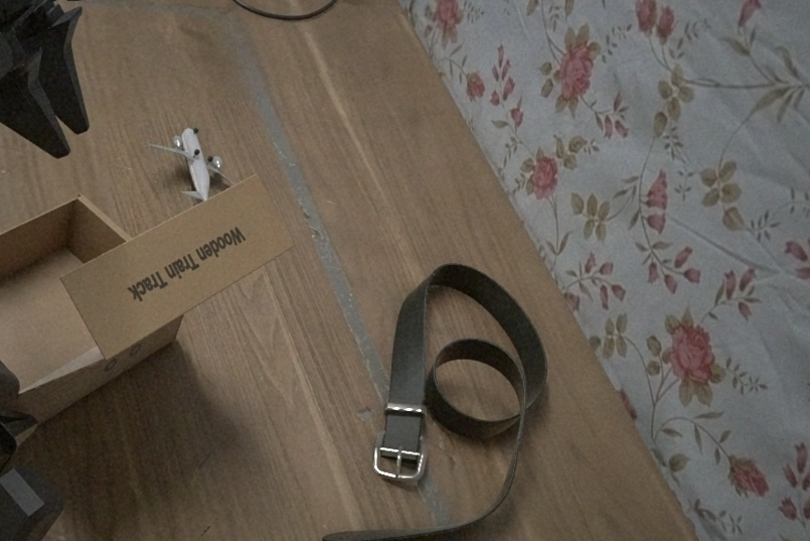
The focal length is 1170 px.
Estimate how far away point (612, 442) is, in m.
1.119
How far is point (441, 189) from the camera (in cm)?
131.1
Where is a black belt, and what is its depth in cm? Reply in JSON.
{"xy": [411, 399], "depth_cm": 105.7}
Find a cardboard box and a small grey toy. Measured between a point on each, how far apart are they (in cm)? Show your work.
Cardboard box: at (73, 312), depth ≈ 101.5 cm
Small grey toy: at (197, 167), depth ≈ 115.5 cm
Difference in the image plane ≈ 17.4 cm
Depth difference = 115.5 - 101.5 = 14.0 cm
Straight-line distance = sqrt(difference in the image plane^2 + depth difference^2) = sqrt(17.4^2 + 14.0^2) = 22.3 cm
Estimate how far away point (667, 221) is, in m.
1.126
